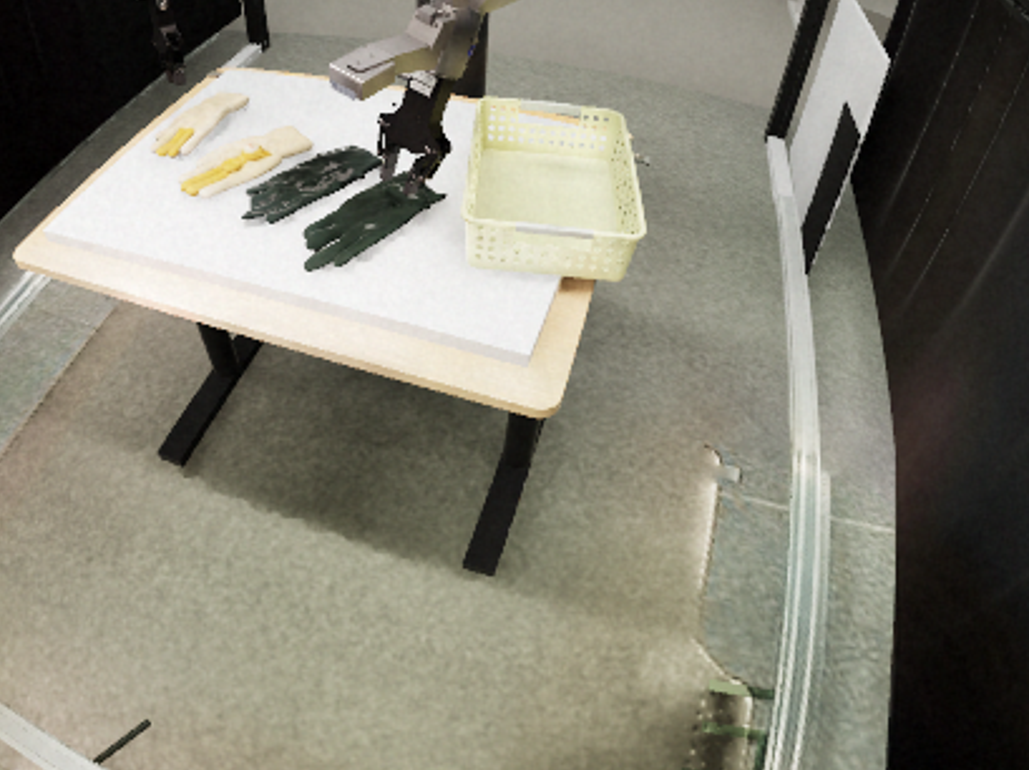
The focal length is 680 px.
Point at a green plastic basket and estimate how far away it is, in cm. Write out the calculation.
Location: (539, 207)
Edges: (466, 180), (641, 197)
Size in the image = √((641 − 466)² + (197 − 180)²) = 176 px
True size ≈ 20.9 cm
Distance = focal length × true size ÷ size in the image = 680 × 20.9 ÷ 176 = 80.7 cm
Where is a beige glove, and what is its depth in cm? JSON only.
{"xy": [200, 182], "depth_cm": 87.8}
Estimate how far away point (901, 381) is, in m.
1.166
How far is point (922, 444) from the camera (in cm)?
102.0
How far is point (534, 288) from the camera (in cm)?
77.2
